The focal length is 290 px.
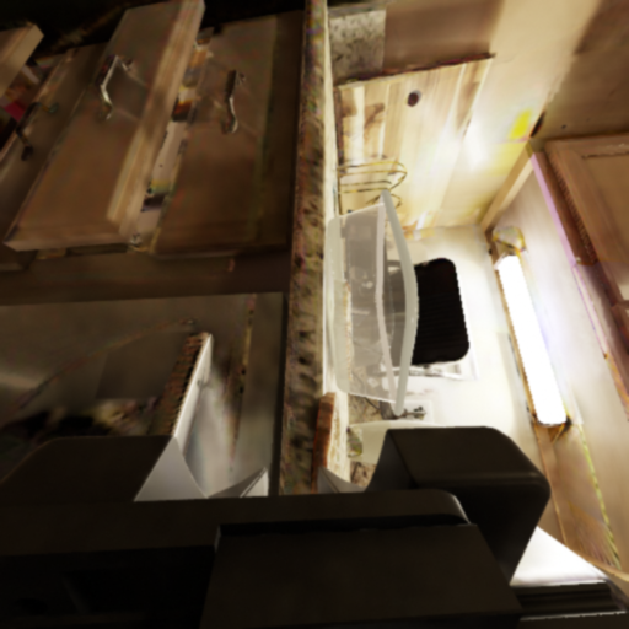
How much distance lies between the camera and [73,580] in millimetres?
32

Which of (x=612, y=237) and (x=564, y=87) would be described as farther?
(x=564, y=87)

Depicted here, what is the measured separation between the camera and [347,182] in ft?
2.552

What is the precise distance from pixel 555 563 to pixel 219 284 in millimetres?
365

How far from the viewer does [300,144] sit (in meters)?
0.314

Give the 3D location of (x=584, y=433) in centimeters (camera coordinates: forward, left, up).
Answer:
(61.1, -56.6, -24.9)

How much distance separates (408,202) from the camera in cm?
87.2

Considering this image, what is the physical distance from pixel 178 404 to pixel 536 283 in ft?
2.863

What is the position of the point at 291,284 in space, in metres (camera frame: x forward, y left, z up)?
(0.249, 0.019, 0.026)

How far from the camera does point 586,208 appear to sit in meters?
0.604

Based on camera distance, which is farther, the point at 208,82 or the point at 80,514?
the point at 208,82

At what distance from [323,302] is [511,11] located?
0.674m

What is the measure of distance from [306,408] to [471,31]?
733mm

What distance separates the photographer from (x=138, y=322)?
279 mm

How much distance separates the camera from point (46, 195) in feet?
1.048

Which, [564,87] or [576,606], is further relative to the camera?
[564,87]

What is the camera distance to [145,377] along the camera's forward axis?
25.6cm
